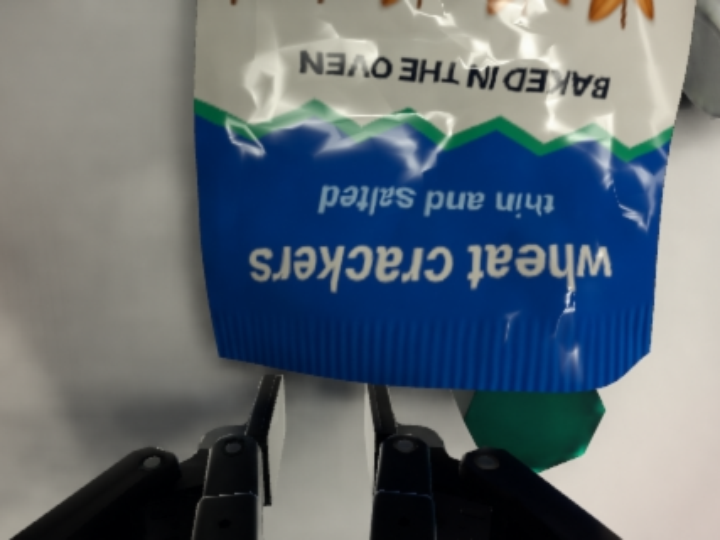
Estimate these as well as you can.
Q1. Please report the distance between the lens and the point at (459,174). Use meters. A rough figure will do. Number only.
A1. 0.14

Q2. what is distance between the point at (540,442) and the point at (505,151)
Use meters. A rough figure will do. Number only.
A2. 0.08

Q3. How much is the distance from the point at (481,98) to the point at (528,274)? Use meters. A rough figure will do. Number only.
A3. 0.05

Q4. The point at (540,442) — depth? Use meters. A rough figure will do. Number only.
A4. 0.15

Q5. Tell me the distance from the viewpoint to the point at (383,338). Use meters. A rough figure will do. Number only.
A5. 0.14

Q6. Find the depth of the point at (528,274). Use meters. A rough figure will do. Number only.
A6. 0.13

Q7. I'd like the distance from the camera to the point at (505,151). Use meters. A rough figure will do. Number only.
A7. 0.14

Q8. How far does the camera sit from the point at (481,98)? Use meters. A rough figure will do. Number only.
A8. 0.14

